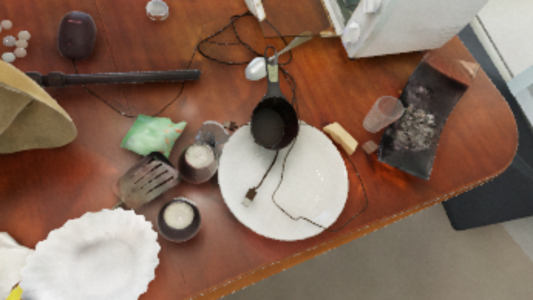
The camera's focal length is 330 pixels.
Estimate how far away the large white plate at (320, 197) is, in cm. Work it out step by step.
Actual size ≈ 21.8 cm
Edges: (219, 182), (347, 182)
Size in pixels = 347 - 219 = 128 px
Depth = focal length · actual size / size in pixels = 330 · 21.8 / 128 = 56.2 cm
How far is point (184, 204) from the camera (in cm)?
46.9
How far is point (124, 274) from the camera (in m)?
0.475
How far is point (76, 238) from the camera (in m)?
0.460
